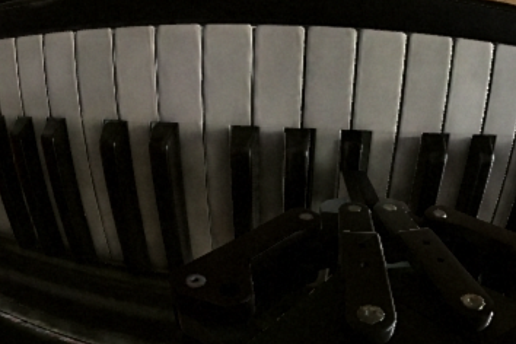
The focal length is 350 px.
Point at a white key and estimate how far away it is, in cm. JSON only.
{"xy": [282, 88], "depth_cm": 15.9}
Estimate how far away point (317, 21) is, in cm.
16.7
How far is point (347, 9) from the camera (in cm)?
16.5
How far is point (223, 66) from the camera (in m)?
0.157
